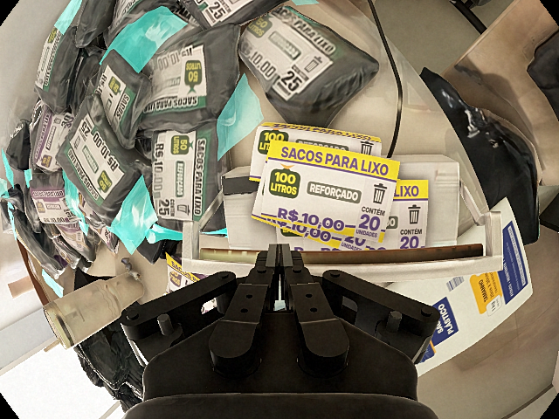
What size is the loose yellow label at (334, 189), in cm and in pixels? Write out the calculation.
Real size ≈ 14.6 cm
Endpoints: (265, 175), (392, 202)
Size in pixels = √((392 − 265)² + (202 − 175)²) = 130 px
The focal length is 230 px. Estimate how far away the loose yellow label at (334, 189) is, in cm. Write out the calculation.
Depth = focal length × real size / size in pixels = 230 × 14.6 / 130 = 25.8 cm
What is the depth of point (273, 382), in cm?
4.9
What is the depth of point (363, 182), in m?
0.234
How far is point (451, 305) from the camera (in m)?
0.268
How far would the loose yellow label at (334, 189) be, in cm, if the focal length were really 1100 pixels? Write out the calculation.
Depth = focal length × real size / size in pixels = 1100 × 14.6 / 130 = 123.5 cm
